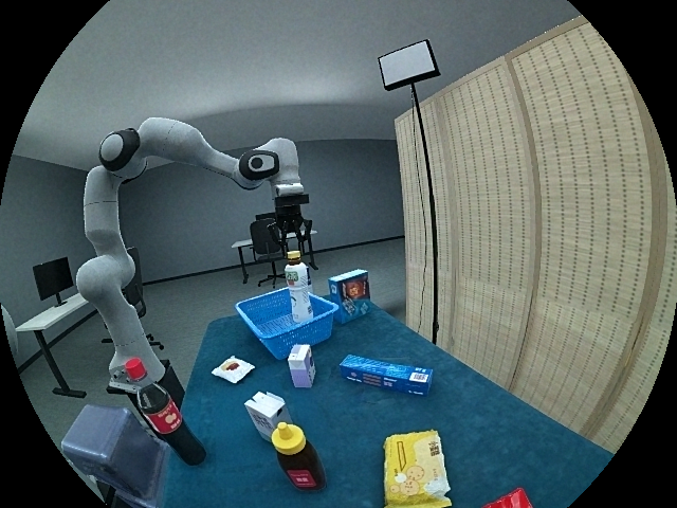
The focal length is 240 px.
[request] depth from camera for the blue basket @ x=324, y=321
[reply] Judging by eye, the blue basket @ x=324, y=321 is 68.7 centimetres from the camera.
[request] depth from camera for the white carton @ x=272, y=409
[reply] Judging by eye, the white carton @ x=272, y=409 is 31.8 centimetres from the camera.
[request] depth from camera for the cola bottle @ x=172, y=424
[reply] Judging by eye, the cola bottle @ x=172, y=424 is 24.0 centimetres from the camera.
